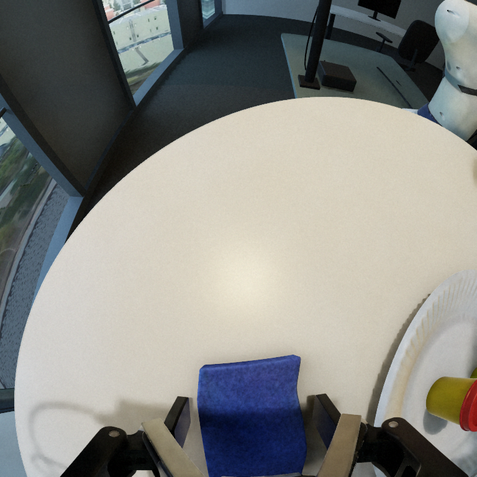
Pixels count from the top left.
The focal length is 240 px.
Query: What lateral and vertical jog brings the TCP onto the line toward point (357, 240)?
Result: right by 3.6 in, up by 4.4 in
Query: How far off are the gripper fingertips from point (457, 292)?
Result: 7.7 in
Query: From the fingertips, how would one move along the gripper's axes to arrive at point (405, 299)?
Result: right by 5.2 in, up by 2.4 in, forward by 1.0 in
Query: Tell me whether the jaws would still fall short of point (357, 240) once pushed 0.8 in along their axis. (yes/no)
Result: yes
